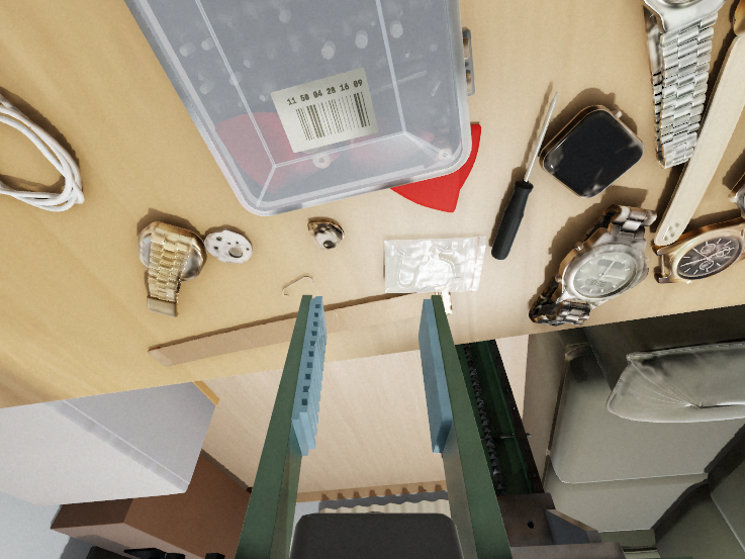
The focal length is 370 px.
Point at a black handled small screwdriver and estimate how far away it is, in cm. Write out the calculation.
Position in the image: (506, 226)
Edges: (496, 259), (557, 96)
Span in the image = √((557 − 496)² + (259 − 96)²) = 174 px
Physical span ≈ 8.8 cm
Distance = focal length × physical span ÷ span in the image = 370 × 8.8 ÷ 174 = 18.7 cm
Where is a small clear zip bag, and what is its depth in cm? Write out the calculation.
Position in the image: (441, 264)
Edges: (385, 266), (482, 264)
Span in the image = √((482 − 385)² + (266 − 264)²) = 97 px
Physical span ≈ 5.9 cm
Distance = focal length × physical span ÷ span in the image = 370 × 5.9 ÷ 97 = 22.5 cm
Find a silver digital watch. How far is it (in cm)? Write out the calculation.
Position in the image: (594, 276)
Edges: (557, 326), (651, 210)
Span in the image = √((651 − 557)² + (326 − 210)²) = 149 px
Physical span ≈ 8.8 cm
Distance = focal length × physical span ÷ span in the image = 370 × 8.8 ÷ 149 = 21.9 cm
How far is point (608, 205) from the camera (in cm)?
20.3
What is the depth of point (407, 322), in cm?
26.7
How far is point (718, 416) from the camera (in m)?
0.856
